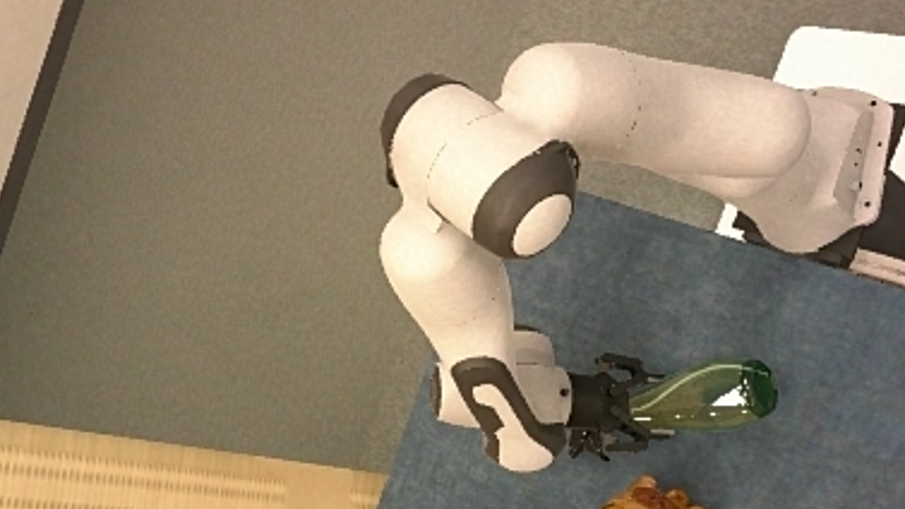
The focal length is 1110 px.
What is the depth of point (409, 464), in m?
1.851
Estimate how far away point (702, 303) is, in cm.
154.5
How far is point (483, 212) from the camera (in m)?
0.983
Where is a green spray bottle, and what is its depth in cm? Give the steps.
Pixel: (704, 397)
Opposite edges: (703, 360), (703, 431)
Size in pixels = 431 - 360 = 71 px
Physical size ≈ 9.2 cm
Depth = focal length * physical size / size in pixels = 1110 * 9.2 / 71 = 143.8 cm
